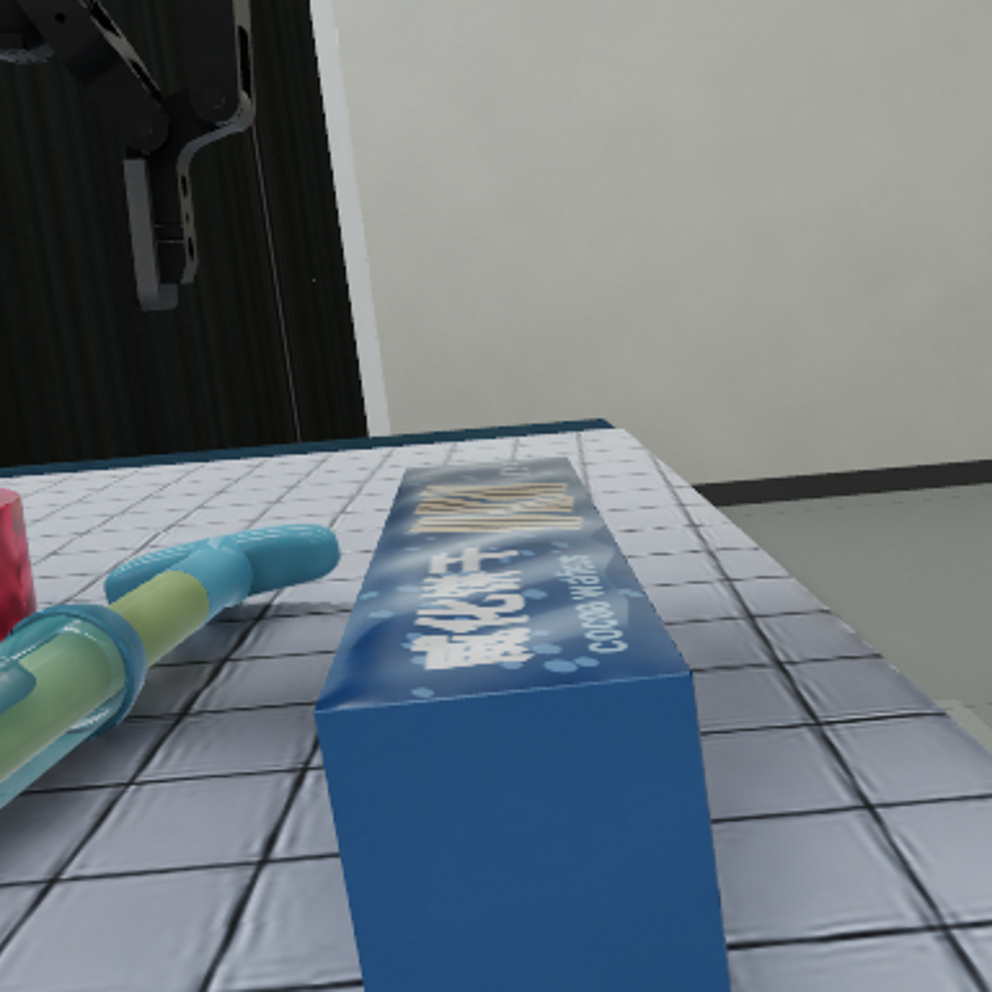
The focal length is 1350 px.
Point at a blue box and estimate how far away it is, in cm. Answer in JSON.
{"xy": [492, 856], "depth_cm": 17.4}
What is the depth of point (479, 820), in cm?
17.3
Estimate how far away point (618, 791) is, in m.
0.17
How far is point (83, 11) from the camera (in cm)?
32.6
